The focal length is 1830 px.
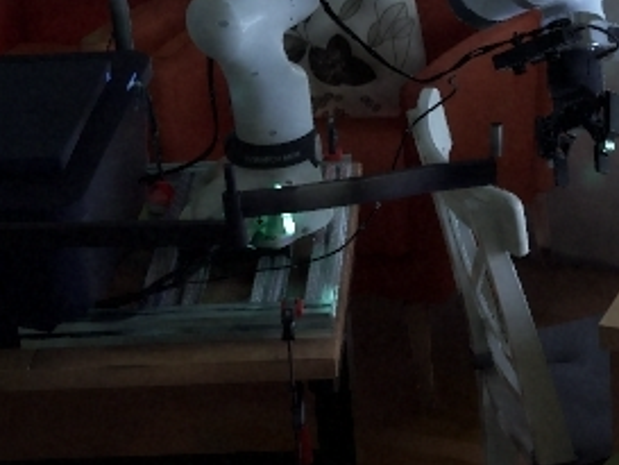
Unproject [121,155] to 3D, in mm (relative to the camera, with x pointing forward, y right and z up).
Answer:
(2657, -273, 112)

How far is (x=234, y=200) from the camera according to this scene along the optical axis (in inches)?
80.97

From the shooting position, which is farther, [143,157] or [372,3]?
[372,3]

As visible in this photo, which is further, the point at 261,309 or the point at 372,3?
the point at 372,3

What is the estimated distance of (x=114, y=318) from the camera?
8.064 feet

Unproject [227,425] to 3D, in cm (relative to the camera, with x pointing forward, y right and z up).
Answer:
(363.0, -16.1, -38.0)

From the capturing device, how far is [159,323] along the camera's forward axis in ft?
8.032

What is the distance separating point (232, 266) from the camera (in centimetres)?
264.4

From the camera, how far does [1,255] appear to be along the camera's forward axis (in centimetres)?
240.9

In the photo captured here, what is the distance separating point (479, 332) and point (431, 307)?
45.10 inches

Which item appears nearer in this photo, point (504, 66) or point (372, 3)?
point (504, 66)

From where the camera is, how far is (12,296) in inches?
96.13

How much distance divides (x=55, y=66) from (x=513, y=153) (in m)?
1.244

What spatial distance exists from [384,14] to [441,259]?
0.568 m

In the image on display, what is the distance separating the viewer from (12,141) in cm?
250.4

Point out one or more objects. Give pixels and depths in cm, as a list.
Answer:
- chair (545,447): 254.8 cm

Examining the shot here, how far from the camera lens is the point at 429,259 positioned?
11.356 feet

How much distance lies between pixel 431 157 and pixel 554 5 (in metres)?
0.266
